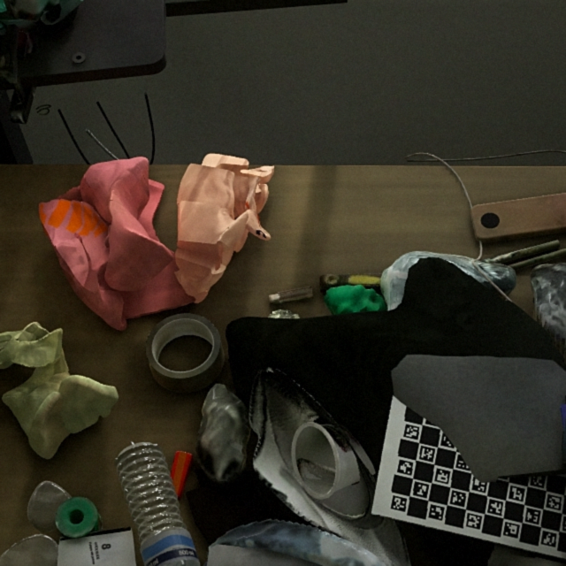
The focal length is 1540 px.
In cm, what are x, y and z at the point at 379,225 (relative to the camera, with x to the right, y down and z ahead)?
(12.9, -7.7, 205.2)

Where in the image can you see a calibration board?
(426, 485)

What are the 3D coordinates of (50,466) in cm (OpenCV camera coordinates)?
(-28.7, 22.6, 190.4)

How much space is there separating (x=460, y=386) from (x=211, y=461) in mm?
318

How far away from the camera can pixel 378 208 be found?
2066 millimetres

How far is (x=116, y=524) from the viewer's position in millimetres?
1855

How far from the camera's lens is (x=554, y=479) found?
173.1 cm

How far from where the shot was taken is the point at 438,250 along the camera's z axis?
79.59 inches

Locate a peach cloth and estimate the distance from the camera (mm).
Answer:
(206,238), 1947 mm

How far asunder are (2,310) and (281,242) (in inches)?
14.94

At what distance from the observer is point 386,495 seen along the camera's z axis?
171.0 centimetres

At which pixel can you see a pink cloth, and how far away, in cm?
[116,263], 193.4 cm

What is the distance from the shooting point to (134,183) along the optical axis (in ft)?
6.602

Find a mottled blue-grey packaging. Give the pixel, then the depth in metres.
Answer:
[294,535], 1.753 metres

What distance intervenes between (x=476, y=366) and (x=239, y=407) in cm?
30.1

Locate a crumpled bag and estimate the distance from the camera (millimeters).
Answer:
(224, 464), 1847 millimeters

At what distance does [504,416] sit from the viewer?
1748 millimetres

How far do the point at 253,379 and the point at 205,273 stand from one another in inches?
6.61

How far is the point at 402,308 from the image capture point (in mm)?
1857

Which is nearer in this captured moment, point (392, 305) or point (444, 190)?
point (392, 305)

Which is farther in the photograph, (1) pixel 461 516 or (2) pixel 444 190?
(2) pixel 444 190

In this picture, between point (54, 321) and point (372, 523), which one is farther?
point (54, 321)

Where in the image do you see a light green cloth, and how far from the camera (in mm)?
(45, 419), 1870 mm
